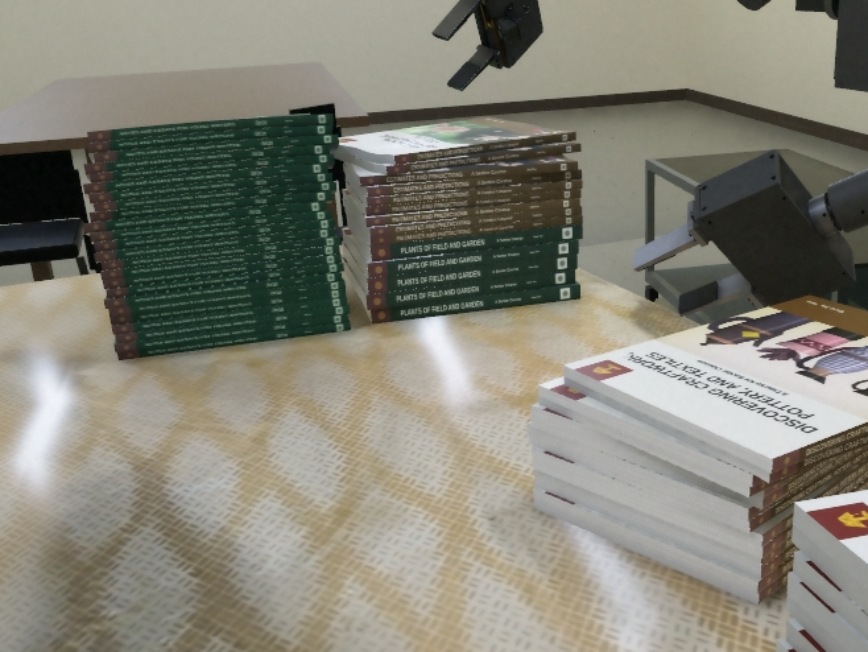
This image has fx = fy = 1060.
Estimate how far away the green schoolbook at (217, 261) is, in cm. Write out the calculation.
True size ~ 27.2 cm
Endpoints: (100, 275), (340, 248)
Size in pixels = sqrt((340 - 100)**2 + (275 - 248)**2) = 242 px
Depth = focal length * true size / size in pixels = 1060 * 27.2 / 242 = 119.1 cm
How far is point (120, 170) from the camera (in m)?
1.18
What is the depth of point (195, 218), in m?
1.21
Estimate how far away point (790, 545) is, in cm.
72.9
